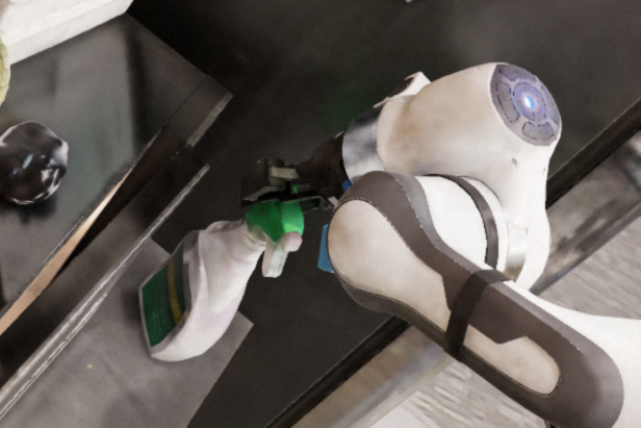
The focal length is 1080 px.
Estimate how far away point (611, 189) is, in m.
1.007
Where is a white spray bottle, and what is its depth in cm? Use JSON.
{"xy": [207, 305], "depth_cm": 112.7}
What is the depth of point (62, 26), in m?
0.943
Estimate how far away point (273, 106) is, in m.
1.137
